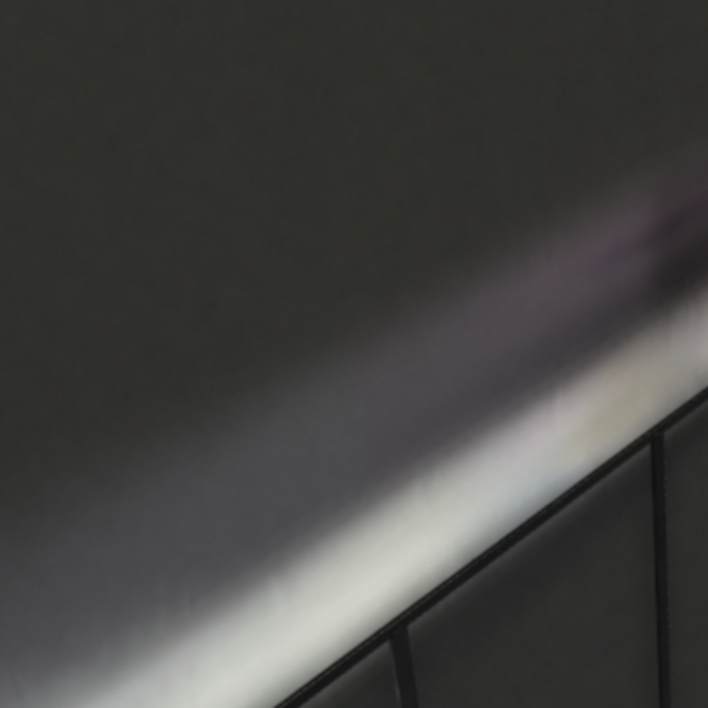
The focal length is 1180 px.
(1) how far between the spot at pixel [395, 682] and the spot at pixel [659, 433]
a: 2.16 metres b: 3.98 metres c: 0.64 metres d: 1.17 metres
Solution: c
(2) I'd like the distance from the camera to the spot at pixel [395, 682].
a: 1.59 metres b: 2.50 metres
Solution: a
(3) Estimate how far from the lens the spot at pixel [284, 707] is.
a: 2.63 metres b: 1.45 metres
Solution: b
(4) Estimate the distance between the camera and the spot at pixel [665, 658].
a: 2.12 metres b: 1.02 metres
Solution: a
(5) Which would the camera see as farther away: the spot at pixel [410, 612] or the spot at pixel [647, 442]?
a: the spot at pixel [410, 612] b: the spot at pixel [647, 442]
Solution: b
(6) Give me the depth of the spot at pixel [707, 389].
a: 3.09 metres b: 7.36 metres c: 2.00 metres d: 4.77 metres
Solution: c
